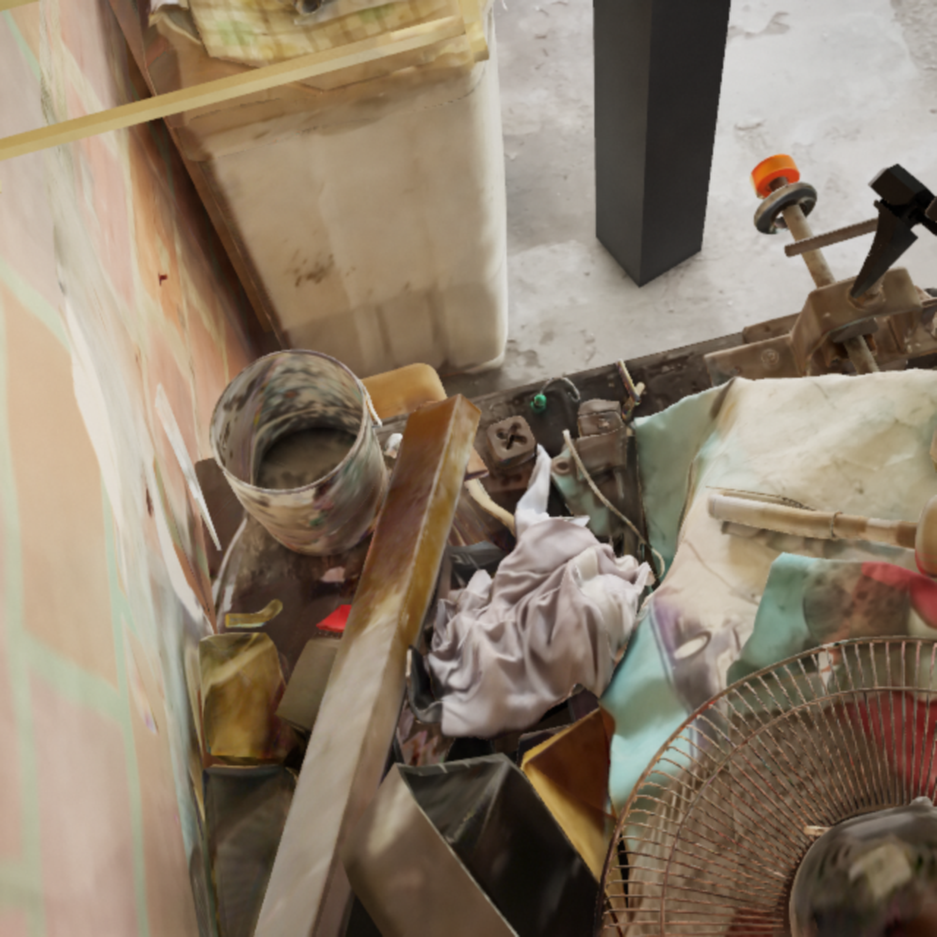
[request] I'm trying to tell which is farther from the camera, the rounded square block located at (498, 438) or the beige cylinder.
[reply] rounded square block
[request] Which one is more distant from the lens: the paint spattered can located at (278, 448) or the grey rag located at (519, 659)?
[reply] paint spattered can
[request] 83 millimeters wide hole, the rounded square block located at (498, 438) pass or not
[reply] Yes
